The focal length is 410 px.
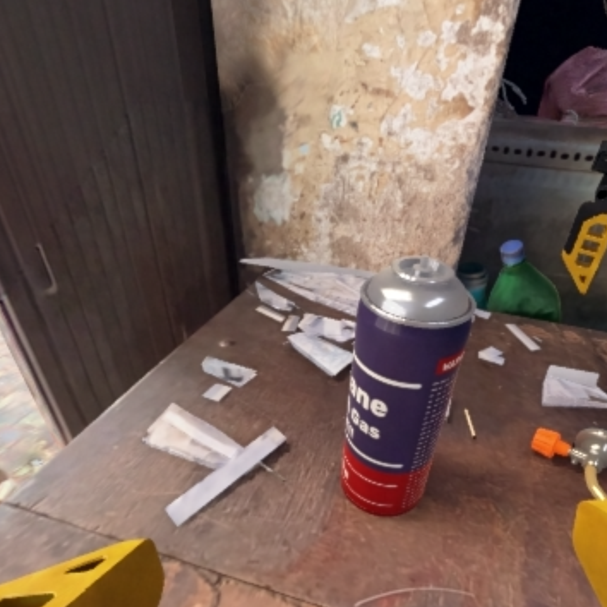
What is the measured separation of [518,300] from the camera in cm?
53.1

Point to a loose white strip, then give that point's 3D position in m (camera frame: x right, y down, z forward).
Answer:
[187,506], at (-0.076, 0.145, 0.273)

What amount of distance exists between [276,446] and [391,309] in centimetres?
17.0

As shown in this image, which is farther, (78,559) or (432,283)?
(432,283)

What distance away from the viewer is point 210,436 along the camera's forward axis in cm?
32.3

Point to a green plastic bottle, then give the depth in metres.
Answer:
[516, 297], 0.531 metres

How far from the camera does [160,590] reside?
0.087m

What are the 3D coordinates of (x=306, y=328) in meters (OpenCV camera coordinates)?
(0.010, 0.040, 0.489)

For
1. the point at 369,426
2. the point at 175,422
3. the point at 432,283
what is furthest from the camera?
the point at 175,422

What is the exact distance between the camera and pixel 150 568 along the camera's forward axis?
0.279ft

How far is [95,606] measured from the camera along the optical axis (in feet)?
0.223

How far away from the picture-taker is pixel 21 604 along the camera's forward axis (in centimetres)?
6.8

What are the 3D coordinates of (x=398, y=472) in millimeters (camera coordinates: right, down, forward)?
(63, 112, 240)

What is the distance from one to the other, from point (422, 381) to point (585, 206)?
172 mm

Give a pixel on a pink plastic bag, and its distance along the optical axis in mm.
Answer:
(604,95), 668 mm

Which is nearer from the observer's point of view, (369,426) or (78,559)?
(78,559)

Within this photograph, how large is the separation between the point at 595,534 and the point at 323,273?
539 millimetres

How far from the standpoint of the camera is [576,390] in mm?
370

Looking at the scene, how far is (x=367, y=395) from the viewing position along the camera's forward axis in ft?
0.741

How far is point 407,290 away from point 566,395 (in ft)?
0.918
